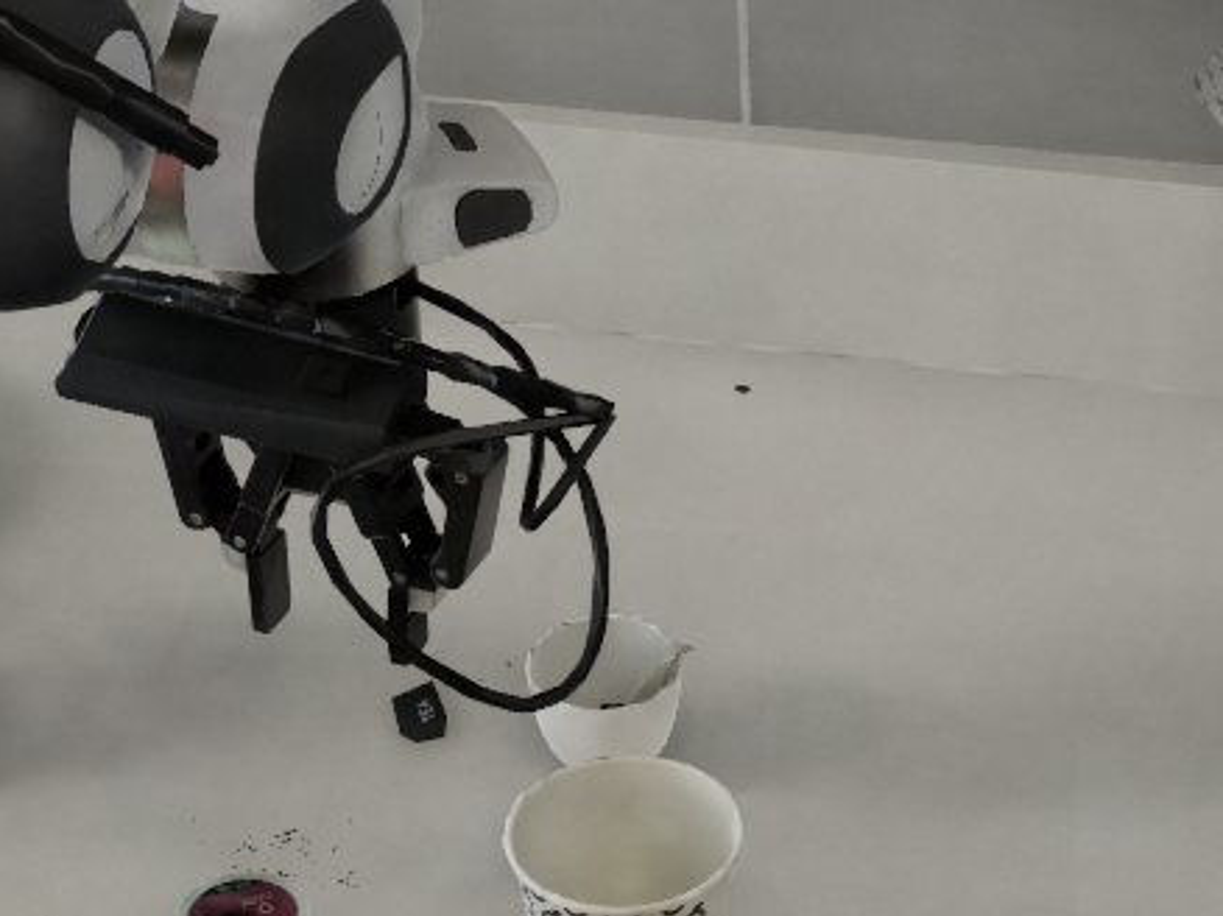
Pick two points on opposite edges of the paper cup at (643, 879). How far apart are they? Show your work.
True span ≈ 7.8 cm
Opposite edges: (519, 879), (730, 879)
Span in the image = 730 − 519 = 211 px
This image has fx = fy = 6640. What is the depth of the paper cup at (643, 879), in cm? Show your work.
Distance = focal length × true span / span in the image = 6640 × 7.8 / 211 = 245.5 cm
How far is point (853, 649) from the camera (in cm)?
270.1
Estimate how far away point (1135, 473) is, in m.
2.781
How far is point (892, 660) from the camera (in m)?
2.693
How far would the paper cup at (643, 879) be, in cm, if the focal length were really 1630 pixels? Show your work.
Distance = focal length × true span / span in the image = 1630 × 7.8 / 211 = 60.3 cm
